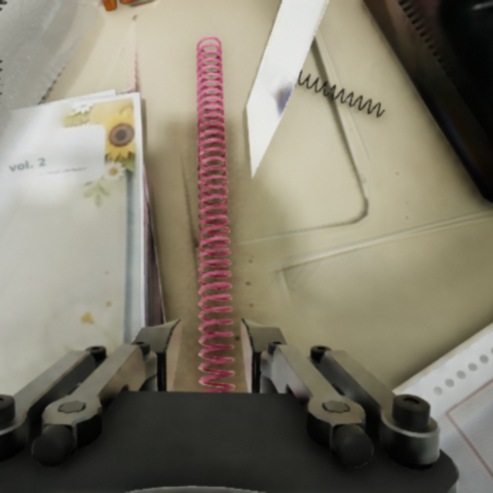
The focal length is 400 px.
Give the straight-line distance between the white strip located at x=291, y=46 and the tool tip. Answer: 15.3 cm
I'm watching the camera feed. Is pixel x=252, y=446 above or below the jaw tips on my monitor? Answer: below
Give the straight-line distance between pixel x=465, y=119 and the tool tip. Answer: 16.4 cm
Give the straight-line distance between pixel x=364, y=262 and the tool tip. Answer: 8.5 cm
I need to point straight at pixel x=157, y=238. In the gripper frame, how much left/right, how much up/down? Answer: left 3.1 cm, up 3.8 cm
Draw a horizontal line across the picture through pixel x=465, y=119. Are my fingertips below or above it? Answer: below
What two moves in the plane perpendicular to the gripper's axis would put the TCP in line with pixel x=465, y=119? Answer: right 12.8 cm, up 10.0 cm
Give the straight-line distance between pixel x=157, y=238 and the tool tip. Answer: 6.2 cm
